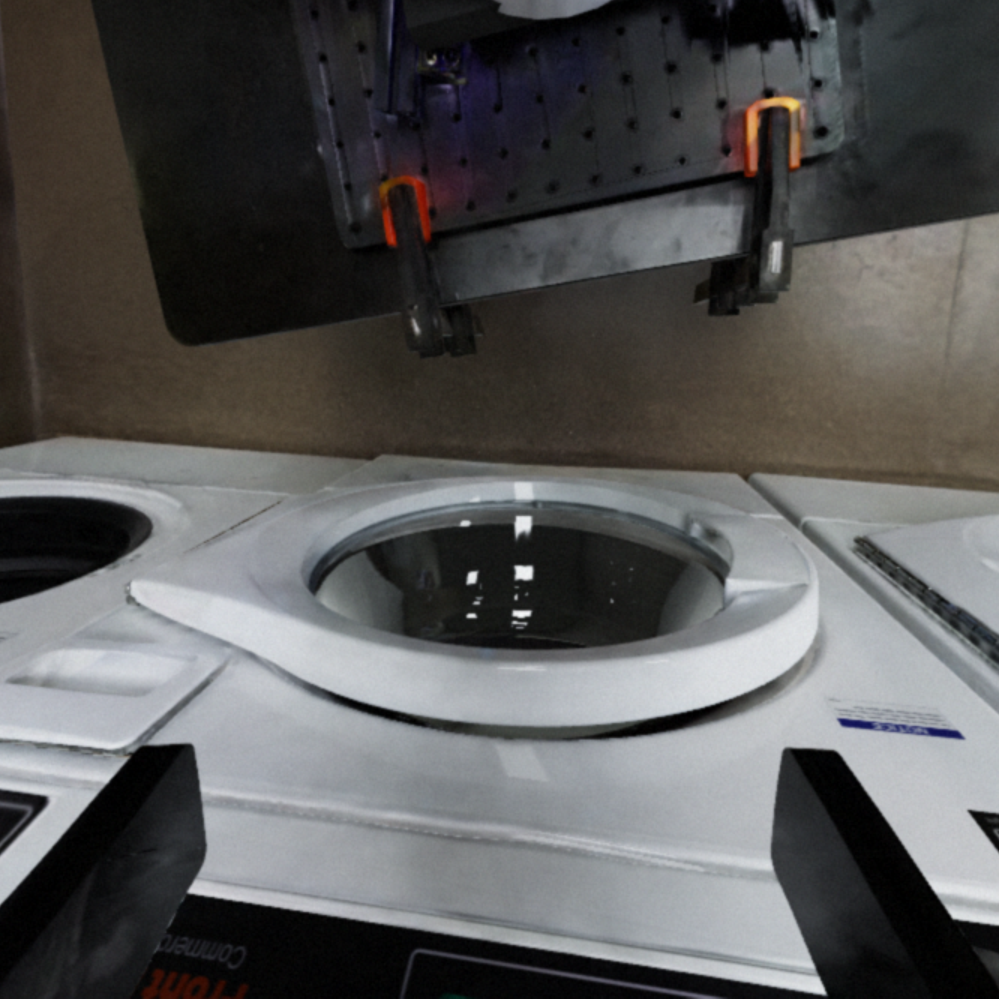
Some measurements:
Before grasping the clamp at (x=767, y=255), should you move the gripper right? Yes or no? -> Yes.
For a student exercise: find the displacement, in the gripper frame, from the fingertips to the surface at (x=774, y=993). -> The arm brings its fingertips to the surface at (x=774, y=993) by translating the gripper 10.4 cm to the right, 18.7 cm down and 8.4 cm forward.
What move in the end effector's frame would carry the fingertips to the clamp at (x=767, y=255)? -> The TCP reaches the clamp at (x=767, y=255) after a tool-frame translation of 13.9 cm to the right, 9.5 cm up and 23.5 cm forward.
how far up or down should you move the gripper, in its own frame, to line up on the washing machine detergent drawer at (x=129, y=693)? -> In gripper coordinates, the vertical correction needed to align with the washing machine detergent drawer at (x=129, y=693) is 19.1 cm down.
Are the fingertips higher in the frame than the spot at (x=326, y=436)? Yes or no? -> No.
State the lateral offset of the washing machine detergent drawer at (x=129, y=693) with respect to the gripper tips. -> Taken left-right from the claw, the washing machine detergent drawer at (x=129, y=693) is located 25.8 cm to the left.
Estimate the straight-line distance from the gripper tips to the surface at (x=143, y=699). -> Straight-line range from the fingertips to the surface at (x=143, y=699): 36.3 cm.
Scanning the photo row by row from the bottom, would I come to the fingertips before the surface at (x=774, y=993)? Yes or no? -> No.
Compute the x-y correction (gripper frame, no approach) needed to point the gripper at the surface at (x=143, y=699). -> The sideways and vertical offset from the gripper's axis to the surface at (x=143, y=699) is 22.6 cm to the left and 17.0 cm down.
